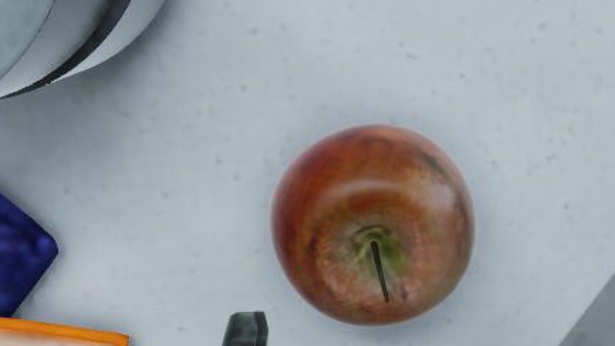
Q1. Compute the norm of the vector from the spot at (132, 36) to the red apple at (369, 194).
A1. 98 millimetres

Q2. how far is the spot at (58, 40) from the spot at (463, 257) in real life
A2. 130 millimetres

Q3. Please compute the straight-line distance between the spot at (101, 3) and the spot at (611, 295).
A3. 353 millimetres

Q4. depth from camera for the red apple at (369, 194)
A4. 233 millimetres

Q5. I want to know how far the spot at (463, 257) is from the camera.
A5. 242 millimetres

Q6. How far is the spot at (81, 6) away from the spot at (402, 309)?
A6. 125 millimetres

Q7. Could you estimate how far the spot at (402, 309) is from the camera?
A7. 242 millimetres

